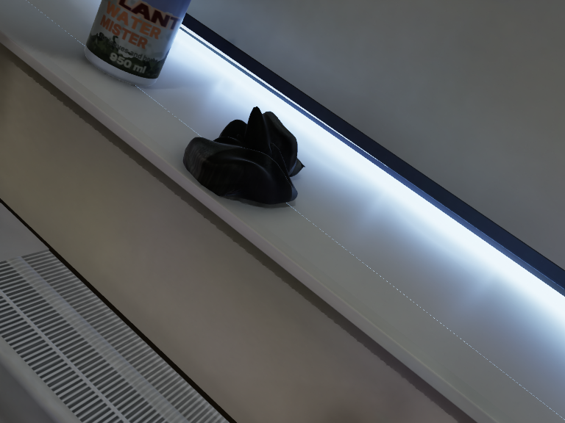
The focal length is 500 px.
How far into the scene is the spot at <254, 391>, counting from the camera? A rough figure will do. about 46 centimeters
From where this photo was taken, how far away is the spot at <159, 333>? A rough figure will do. about 50 centimeters
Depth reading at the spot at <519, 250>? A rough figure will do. about 68 centimeters
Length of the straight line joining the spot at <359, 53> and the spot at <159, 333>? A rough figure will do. about 50 centimeters
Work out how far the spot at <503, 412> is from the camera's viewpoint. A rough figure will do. about 36 centimeters
